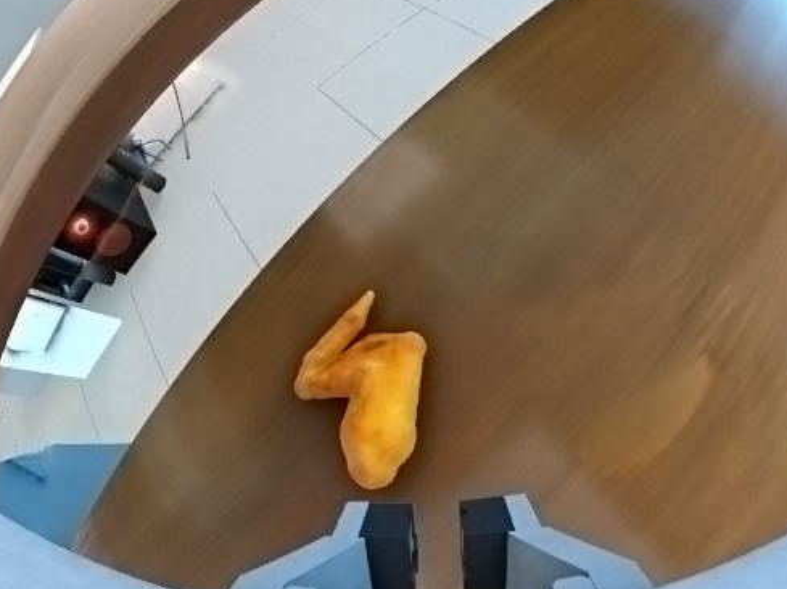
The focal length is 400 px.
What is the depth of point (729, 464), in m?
0.115
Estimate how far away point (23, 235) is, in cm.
6.2
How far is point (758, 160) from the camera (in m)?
0.137
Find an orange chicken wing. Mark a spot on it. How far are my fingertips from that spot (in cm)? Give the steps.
Where the fingertips would meet: at (438, 523), depth ~ 8.2 cm
Orange chicken wing: at (380, 436), depth ~ 12.6 cm
Forward = object depth - fingertip depth = 12.6 - 8.2 = 4.4 cm
Right of the fingertips ~ -1.8 cm
Down from the fingertips ~ -0.6 cm
Distance = sqrt(forward**2 + right**2 + down**2) = sqrt(4.4**2 + (-1.8)**2 + (-0.6)**2) = 4.8 cm
